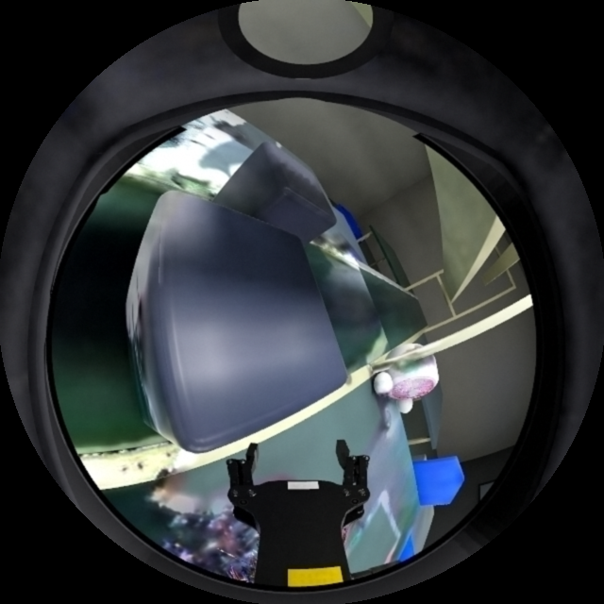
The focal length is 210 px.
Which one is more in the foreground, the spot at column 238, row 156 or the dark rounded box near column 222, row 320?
The dark rounded box near column 222, row 320.
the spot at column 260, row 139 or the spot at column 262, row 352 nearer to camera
The spot at column 262, row 352.
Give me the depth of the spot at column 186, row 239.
About 0.103 m.
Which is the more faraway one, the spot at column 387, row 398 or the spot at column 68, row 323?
The spot at column 387, row 398.
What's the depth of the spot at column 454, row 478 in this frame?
About 0.514 m.
